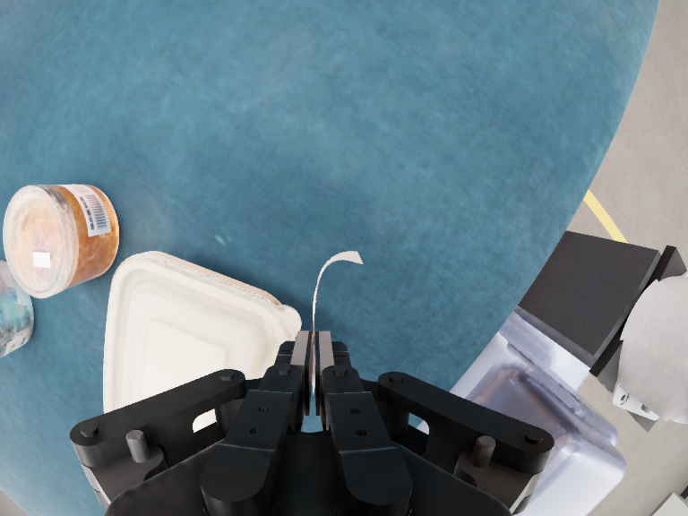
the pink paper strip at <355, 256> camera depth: 14.1cm.
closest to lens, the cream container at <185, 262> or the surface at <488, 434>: The surface at <488, 434>.
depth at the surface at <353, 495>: 4.8cm.
